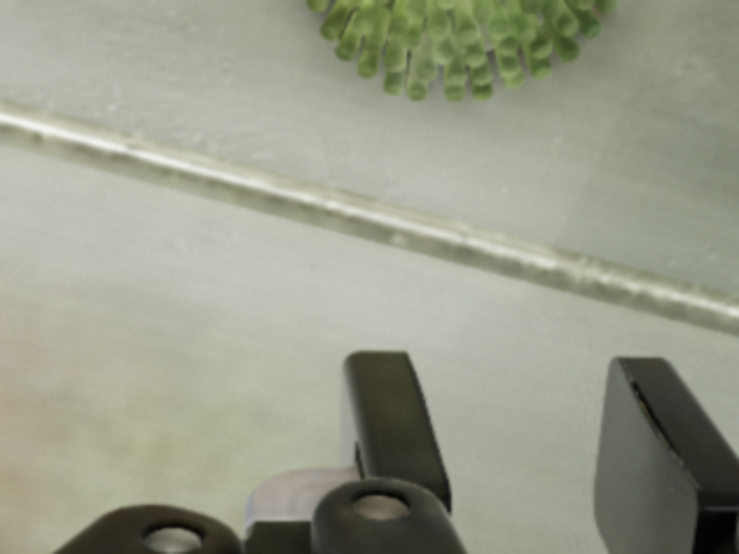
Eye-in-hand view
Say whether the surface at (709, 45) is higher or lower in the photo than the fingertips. The surface at (709, 45) is higher in the photo.
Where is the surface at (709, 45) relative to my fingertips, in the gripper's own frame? Move 7.8 centimeters right, 1.5 centimeters up and 18.2 centimeters forward.
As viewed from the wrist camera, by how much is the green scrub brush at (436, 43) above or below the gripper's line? Move 2.1 centimeters up.
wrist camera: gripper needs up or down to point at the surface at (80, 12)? It's up.
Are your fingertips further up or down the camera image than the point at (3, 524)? In the camera image, the fingertips appear further up.
